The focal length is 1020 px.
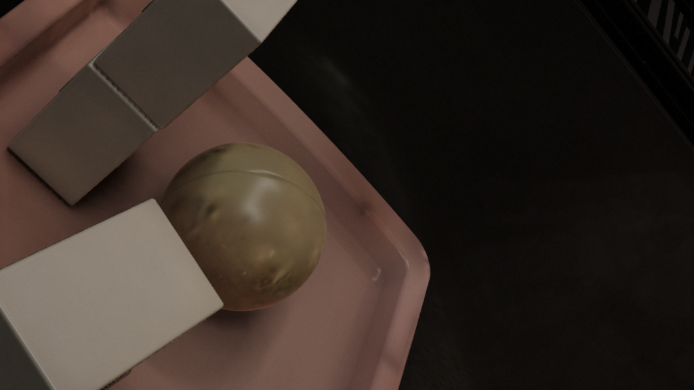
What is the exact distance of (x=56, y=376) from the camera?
134 mm

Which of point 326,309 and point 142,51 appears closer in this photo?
point 142,51

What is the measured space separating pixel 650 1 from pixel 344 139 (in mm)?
437

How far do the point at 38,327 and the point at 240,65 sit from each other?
18.2cm

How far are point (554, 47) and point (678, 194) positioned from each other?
0.113 metres

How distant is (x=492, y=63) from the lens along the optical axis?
473 mm

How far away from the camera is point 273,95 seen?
31.3 centimetres

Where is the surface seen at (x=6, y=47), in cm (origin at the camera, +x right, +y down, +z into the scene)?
(-8.2, -3.5, 24.4)

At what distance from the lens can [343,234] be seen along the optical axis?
1.042ft

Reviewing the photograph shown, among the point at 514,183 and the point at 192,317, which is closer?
the point at 192,317

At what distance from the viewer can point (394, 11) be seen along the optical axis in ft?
1.400

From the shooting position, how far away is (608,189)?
50.2cm

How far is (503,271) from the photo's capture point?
0.391 meters

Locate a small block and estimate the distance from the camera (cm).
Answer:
(87, 151), 23.5 cm

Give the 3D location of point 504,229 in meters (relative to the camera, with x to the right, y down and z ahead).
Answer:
(0.063, 0.014, 0.407)

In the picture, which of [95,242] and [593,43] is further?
[593,43]

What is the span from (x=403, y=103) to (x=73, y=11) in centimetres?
15.8

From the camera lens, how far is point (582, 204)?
472 millimetres
